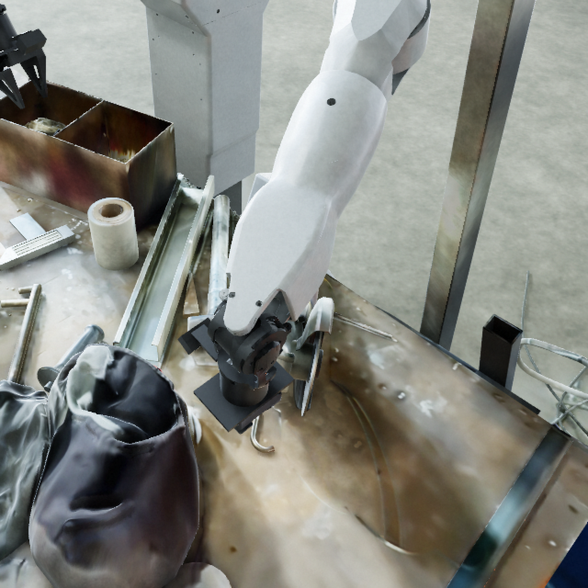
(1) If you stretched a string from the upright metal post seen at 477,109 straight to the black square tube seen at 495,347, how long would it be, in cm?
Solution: 38.9cm
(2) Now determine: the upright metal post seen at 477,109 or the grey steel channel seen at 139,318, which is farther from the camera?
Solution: The grey steel channel
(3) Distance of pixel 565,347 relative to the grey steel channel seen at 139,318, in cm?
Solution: 173.1cm
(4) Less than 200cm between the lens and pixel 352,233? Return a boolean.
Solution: False
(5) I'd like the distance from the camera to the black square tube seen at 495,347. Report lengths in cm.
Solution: 107.2cm
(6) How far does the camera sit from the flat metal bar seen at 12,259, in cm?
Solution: 124.5cm
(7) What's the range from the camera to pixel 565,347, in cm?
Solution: 243.9cm
